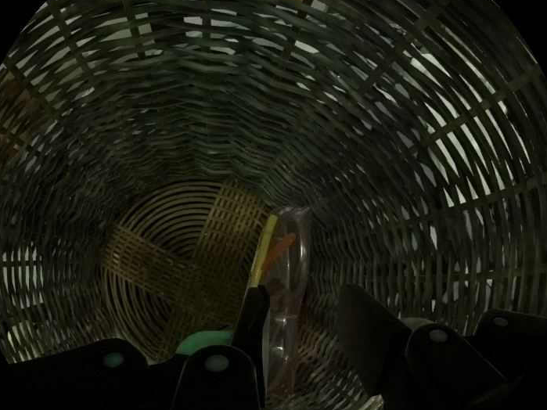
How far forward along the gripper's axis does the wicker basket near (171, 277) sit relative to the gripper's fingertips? roughly 7.1 cm
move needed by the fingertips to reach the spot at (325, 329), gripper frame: right by 2.9 cm / down by 5.2 cm / forward by 6.0 cm
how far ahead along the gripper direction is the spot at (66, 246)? roughly 2.0 cm
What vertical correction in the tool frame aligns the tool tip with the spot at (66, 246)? up by 1.1 cm
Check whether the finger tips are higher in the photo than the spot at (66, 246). no
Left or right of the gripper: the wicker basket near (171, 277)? left
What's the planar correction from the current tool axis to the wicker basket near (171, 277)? left by 8.7 cm / down by 1.6 cm
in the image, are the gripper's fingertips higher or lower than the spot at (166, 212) lower
